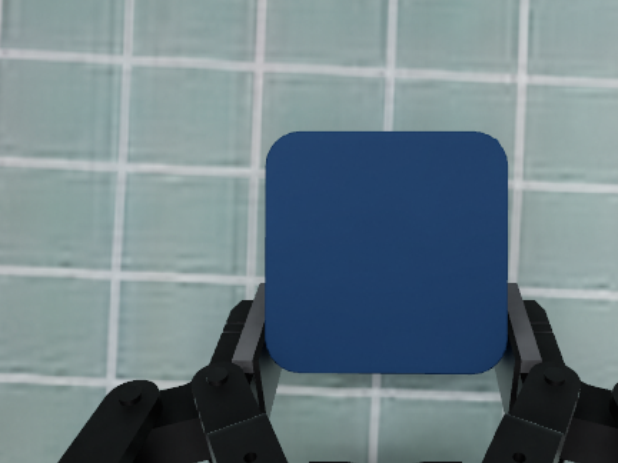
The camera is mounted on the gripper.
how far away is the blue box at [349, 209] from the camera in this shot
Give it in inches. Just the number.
6.0

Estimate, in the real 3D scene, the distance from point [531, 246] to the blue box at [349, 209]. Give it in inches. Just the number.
3.6

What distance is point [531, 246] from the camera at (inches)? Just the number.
8.3

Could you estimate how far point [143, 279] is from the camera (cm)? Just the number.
22.7

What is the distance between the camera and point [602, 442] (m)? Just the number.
0.128

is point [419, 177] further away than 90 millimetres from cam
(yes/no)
yes

